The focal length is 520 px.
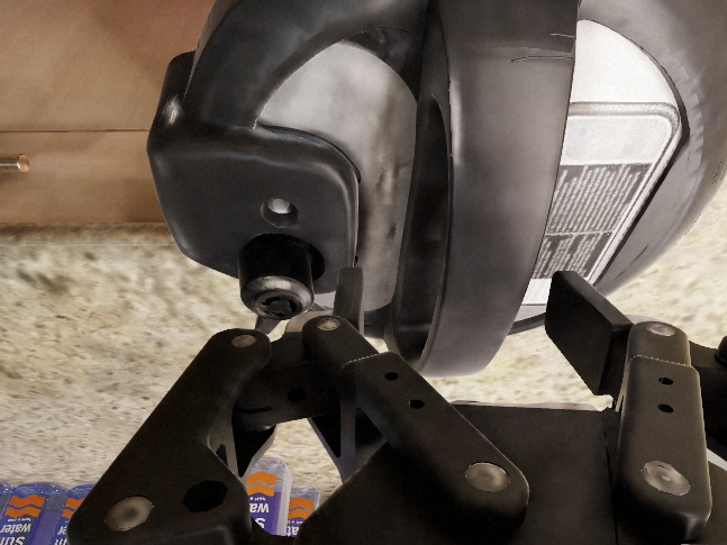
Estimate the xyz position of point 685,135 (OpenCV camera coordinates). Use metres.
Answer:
(0.113, -0.048, 0.182)

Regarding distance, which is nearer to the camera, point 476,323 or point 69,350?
point 476,323

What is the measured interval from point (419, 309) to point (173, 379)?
265 mm

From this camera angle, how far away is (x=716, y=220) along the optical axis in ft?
0.91

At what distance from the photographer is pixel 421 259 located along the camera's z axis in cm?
21.4

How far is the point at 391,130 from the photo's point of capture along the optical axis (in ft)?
0.59

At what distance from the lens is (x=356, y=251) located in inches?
8.89

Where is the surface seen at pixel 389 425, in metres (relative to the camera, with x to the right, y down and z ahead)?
(0.004, 0.025, 0.084)

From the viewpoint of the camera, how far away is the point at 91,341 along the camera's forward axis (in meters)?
0.38

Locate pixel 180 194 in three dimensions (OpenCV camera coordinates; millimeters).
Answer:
(-70, -30, 200)

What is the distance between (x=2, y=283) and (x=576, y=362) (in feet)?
1.12

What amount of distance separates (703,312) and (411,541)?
13.67 inches

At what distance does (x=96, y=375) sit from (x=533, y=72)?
40.7 cm

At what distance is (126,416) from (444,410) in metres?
0.47

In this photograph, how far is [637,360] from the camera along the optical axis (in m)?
0.10

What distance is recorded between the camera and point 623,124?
17.9 cm

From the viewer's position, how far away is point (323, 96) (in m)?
0.17

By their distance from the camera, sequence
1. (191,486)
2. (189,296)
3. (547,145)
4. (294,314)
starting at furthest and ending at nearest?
(189,296)
(294,314)
(547,145)
(191,486)

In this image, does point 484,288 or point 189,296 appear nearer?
point 484,288

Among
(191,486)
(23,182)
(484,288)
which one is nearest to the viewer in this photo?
(191,486)

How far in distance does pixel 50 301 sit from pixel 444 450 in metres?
0.34

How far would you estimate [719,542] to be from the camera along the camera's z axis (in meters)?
0.07

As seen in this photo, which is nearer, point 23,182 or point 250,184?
point 250,184
